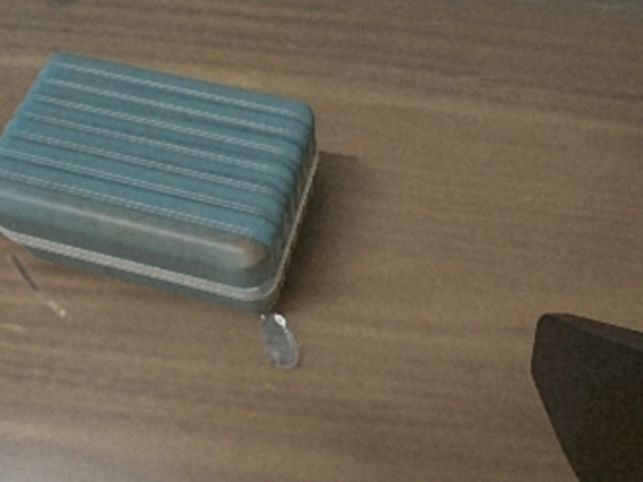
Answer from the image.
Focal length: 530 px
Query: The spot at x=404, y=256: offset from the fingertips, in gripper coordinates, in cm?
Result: 4.6 centimeters right, 2.4 centimeters down, 14.1 centimeters forward
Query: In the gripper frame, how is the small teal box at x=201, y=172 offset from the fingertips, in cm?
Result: 3.0 centimeters left, 1.4 centimeters up, 11.0 centimeters forward
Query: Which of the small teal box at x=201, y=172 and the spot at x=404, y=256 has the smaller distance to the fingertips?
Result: the small teal box at x=201, y=172
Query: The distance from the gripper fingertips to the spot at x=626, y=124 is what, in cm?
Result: around 24.5 centimeters
